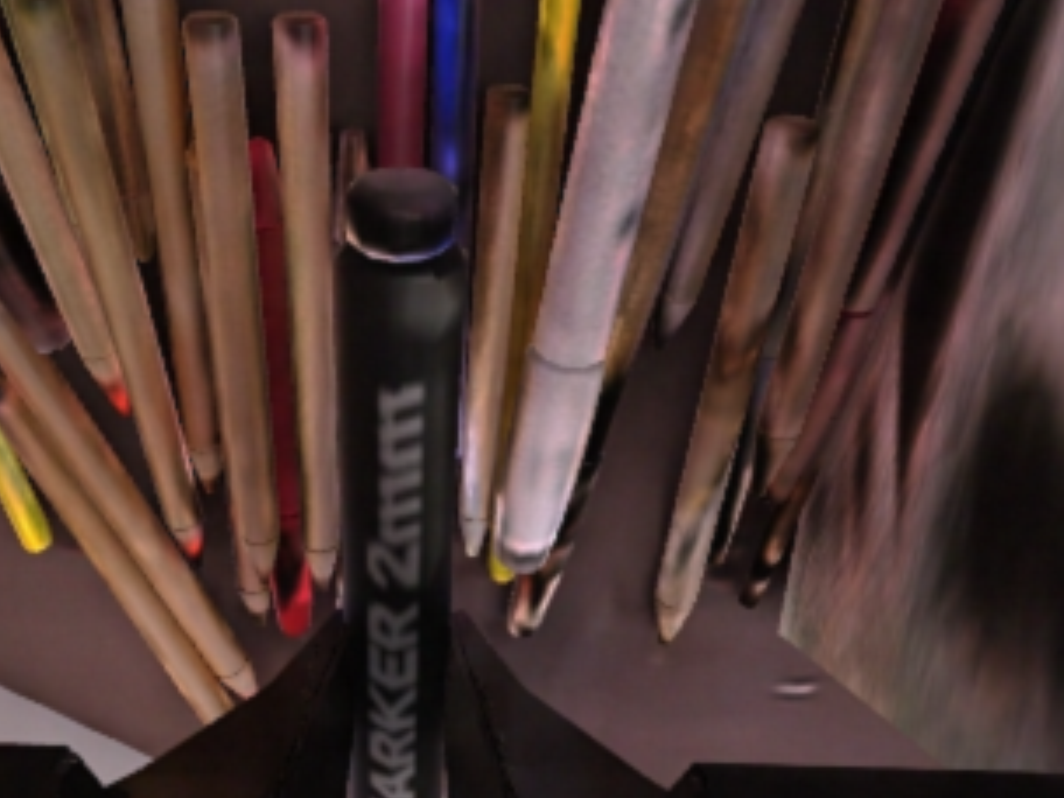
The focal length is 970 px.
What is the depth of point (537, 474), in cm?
18.2
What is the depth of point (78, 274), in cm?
17.5
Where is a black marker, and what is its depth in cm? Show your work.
Pixel: (379, 481)
Edges: (343, 579), (451, 579)
Apparent size = 451 − 343 = 108 px
Physical size ≈ 1.4 cm
Distance from the camera = focal length × physical size / apparent size = 970 × 1.4 / 108 = 12.6 cm
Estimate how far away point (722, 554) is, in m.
0.21
